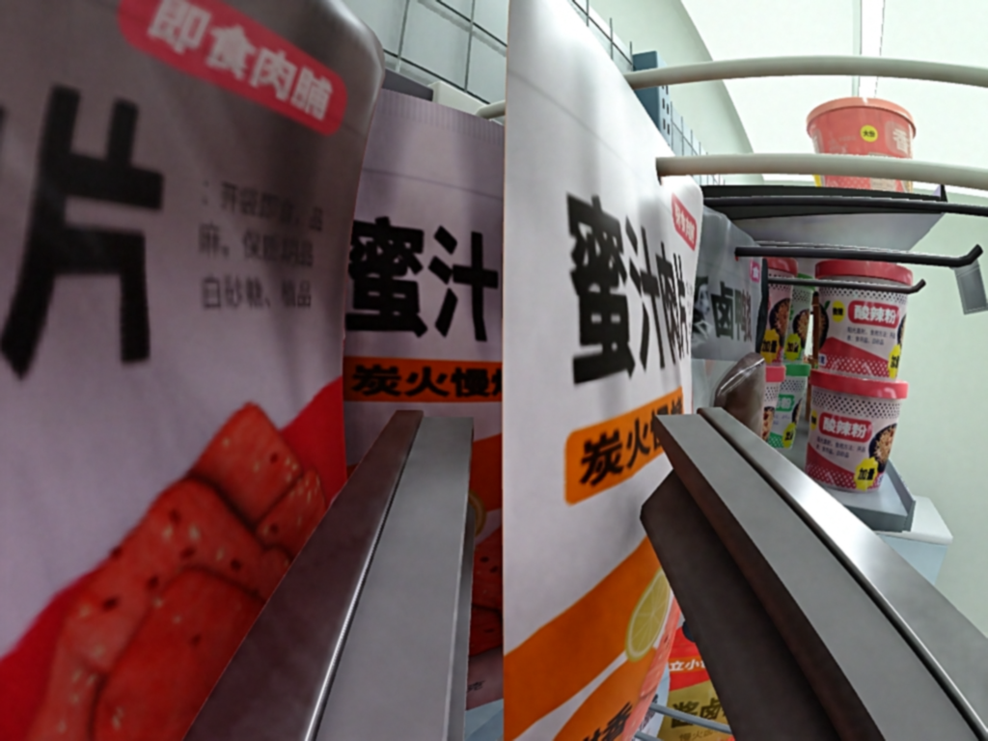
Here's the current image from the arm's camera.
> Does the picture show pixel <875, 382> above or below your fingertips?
above
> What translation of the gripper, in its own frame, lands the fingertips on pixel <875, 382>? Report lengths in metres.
right by 0.342m, down by 0.073m, forward by 0.253m
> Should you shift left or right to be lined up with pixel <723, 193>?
right
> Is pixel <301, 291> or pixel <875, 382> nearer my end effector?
pixel <301, 291>
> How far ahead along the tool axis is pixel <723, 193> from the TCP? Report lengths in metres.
~0.362m
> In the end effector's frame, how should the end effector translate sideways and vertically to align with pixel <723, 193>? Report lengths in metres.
right by 0.209m, up by 0.083m
